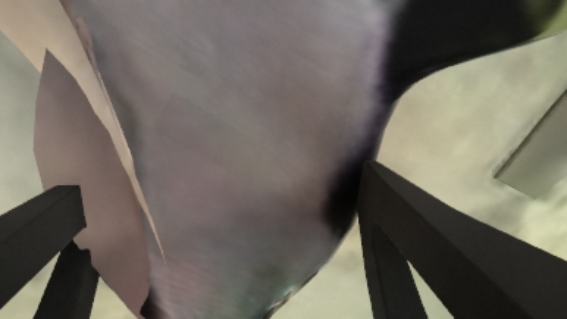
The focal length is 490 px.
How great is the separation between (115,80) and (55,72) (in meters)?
0.01

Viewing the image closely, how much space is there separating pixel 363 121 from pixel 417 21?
24 millimetres

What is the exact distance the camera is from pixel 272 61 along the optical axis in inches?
3.95

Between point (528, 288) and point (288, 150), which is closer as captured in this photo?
point (528, 288)

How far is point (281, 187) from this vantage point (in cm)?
11.4

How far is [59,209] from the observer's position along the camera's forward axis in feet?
0.29

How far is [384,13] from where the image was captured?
3.85 inches

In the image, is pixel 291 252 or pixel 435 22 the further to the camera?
pixel 291 252

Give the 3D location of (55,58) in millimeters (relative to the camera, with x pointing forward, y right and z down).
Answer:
(86, -41, -18)

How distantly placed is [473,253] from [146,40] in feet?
0.21

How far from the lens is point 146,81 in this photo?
9.3 centimetres

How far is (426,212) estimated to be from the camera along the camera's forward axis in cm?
7.9

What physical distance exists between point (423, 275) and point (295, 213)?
1.75 inches

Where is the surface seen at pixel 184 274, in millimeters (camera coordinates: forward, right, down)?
(116, -24, 27)

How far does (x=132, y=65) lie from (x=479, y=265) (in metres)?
0.07

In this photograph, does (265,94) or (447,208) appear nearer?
(447,208)

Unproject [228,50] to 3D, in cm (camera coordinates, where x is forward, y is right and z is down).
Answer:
(9.6, -1.1, -2.2)

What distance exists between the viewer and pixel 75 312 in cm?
9.7

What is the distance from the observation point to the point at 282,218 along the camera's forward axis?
0.12 metres

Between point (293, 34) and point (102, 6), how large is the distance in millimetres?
37

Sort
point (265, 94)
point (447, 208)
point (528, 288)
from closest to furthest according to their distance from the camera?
point (528, 288) < point (447, 208) < point (265, 94)

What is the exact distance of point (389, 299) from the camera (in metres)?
0.10

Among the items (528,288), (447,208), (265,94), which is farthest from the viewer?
(265,94)
